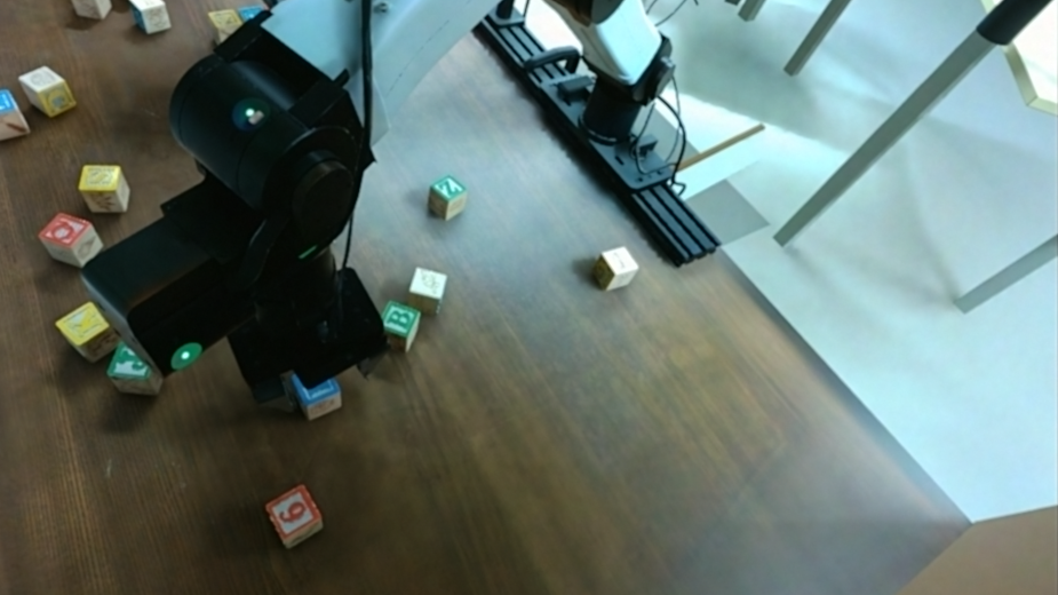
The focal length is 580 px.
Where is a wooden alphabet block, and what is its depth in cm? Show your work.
Pixel: (96, 192)
Endpoints: (80, 188), (128, 188)
Apparent size = 128 - 80 = 48 px
Real size: about 4.4 cm
Distance from the camera = focal length * real size / apparent size = 580 * 4.4 / 48 = 53.2 cm
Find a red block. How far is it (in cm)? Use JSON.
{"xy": [302, 514], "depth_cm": 42.2}
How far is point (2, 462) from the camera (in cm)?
43.2
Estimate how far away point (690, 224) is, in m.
0.67
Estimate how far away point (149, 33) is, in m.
0.71
